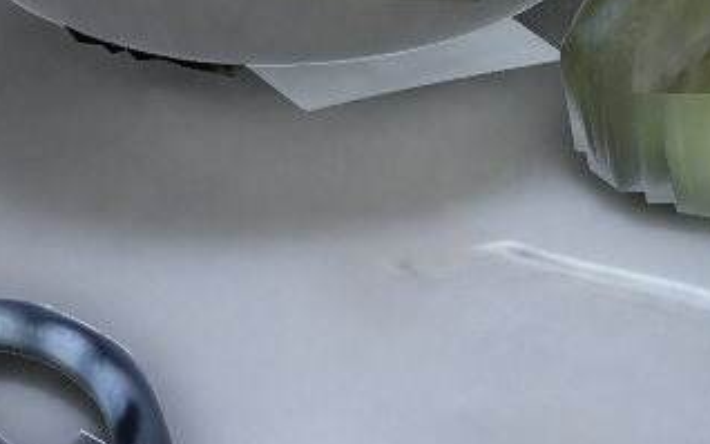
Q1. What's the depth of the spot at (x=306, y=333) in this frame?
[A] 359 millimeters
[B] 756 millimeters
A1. A

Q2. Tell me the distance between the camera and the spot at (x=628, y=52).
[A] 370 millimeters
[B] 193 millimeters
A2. A

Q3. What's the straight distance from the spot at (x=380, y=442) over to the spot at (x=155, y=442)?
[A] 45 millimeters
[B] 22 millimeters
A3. A

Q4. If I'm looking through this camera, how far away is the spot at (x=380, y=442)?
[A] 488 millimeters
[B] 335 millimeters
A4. B

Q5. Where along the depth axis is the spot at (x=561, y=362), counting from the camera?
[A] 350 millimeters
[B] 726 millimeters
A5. A

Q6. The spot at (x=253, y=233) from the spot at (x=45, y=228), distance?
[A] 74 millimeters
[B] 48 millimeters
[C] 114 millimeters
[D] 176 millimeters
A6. B

